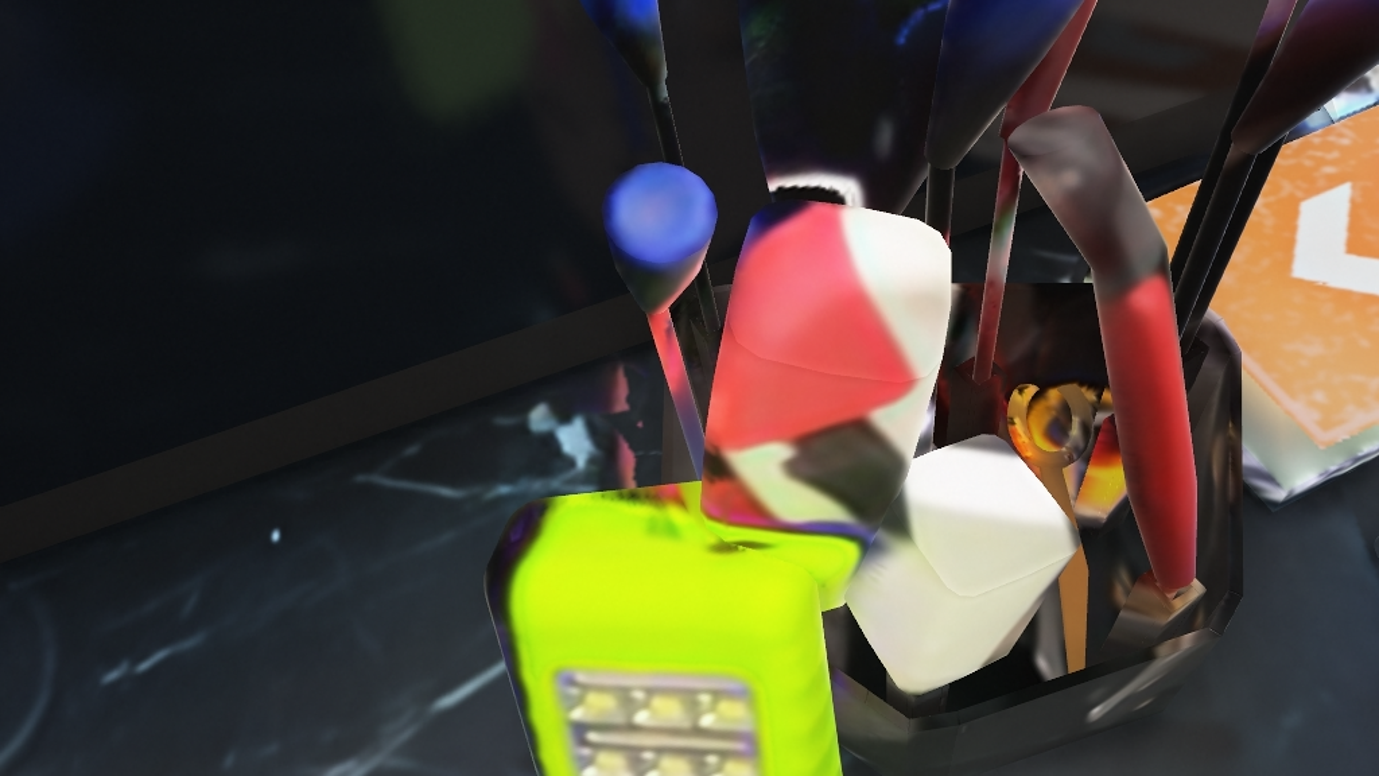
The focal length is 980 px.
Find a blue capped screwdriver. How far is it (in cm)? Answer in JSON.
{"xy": [659, 198], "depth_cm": 15.1}
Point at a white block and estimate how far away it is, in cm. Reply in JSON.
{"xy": [944, 592], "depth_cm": 15.1}
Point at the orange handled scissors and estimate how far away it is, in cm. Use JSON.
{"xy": [1083, 416], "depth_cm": 29.1}
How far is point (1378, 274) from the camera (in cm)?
30.0
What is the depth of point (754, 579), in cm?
17.7
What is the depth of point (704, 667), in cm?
18.6
